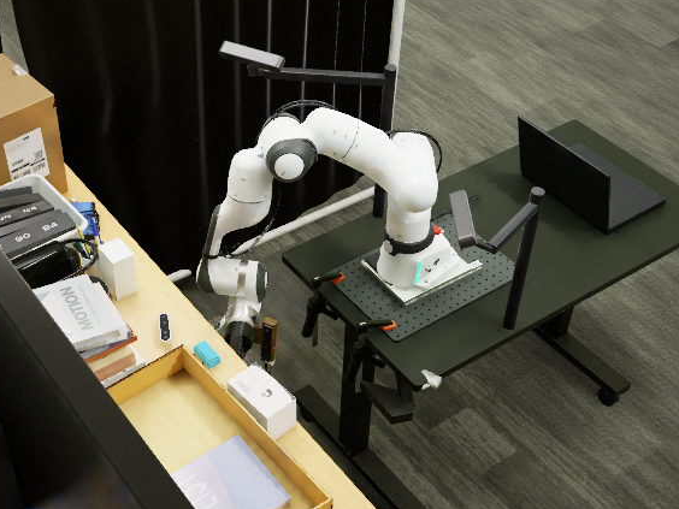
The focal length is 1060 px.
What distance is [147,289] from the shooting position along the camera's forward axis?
2537 mm

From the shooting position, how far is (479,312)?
9.292 feet

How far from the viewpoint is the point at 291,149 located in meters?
2.46

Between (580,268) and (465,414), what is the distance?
2.570 ft

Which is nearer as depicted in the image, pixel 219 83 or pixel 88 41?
pixel 88 41

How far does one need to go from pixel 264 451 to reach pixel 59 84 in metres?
1.48

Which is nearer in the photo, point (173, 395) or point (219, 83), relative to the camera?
point (173, 395)

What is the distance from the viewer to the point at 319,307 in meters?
2.90

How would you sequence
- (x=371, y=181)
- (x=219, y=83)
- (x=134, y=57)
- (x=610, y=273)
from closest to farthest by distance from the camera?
(x=610, y=273) < (x=134, y=57) < (x=219, y=83) < (x=371, y=181)

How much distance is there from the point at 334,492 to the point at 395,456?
1.28m

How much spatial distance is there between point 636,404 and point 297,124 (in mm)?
1702

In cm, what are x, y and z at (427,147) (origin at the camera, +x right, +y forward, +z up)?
(21.7, 265.4, 26.4)

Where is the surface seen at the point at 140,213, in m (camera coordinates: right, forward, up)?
(-0.700, 3.689, 0.144)

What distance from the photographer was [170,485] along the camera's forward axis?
85.6 cm

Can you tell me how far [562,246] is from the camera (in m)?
3.04

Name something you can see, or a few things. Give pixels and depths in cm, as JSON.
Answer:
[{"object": "laptop computer", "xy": [602, 209], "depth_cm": 300.9}, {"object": "white upright box", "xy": [118, 274], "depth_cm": 245.5}]

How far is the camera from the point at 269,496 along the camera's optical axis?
6.893 feet

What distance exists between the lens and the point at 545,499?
10.865 feet
